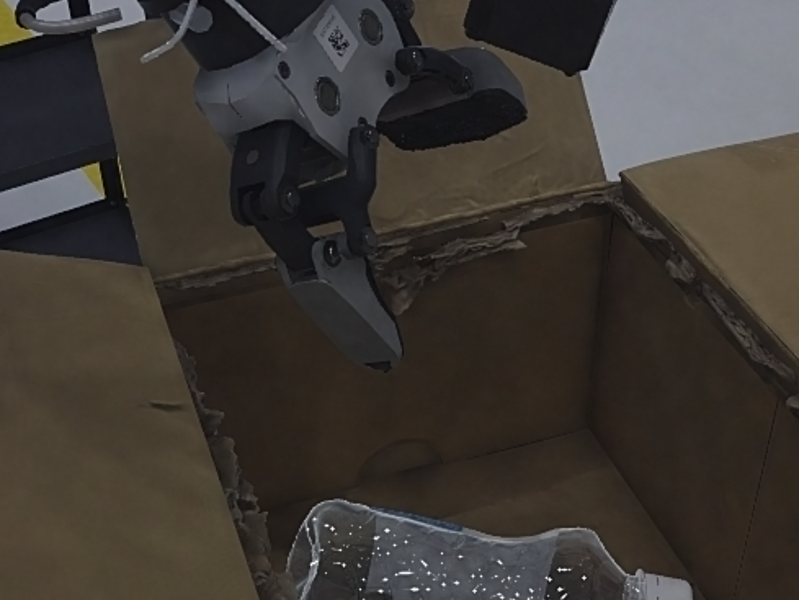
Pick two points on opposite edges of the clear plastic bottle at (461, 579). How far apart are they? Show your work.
Actual span ≈ 15.5 cm
Edges: (287, 565), (645, 595)
Apparent span = √((645 - 287)² + (595 - 565)²) = 359 px
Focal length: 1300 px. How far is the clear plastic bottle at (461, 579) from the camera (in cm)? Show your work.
Depth = focal length × actual span / apparent span = 1300 × 15.5 / 359 = 56.1 cm
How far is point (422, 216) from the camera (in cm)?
60.3
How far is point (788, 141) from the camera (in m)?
0.631
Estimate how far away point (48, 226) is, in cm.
213.6
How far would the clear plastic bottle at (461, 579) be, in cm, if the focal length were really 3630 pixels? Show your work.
Depth = focal length × actual span / apparent span = 3630 × 15.5 / 359 = 156.7 cm
